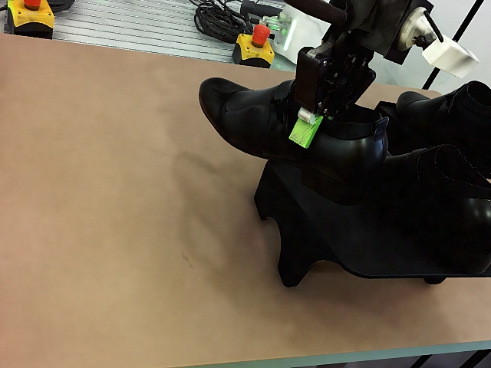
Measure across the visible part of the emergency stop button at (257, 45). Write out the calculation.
True size ≈ 8.2 cm
Edge pixels: (236, 42), (271, 47)
Size in pixels = √((271 - 236)² + (47 - 42)²) = 35 px
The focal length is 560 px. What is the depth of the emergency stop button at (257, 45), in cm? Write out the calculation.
Distance from the camera = focal length × true size / size in pixels = 560 × 8.2 / 35 = 131.2 cm
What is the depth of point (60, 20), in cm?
122.4
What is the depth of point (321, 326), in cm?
65.9
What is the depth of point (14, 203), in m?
0.65
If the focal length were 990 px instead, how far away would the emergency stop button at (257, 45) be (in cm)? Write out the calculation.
Distance from the camera = focal length × true size / size in pixels = 990 × 8.2 / 35 = 231.9 cm
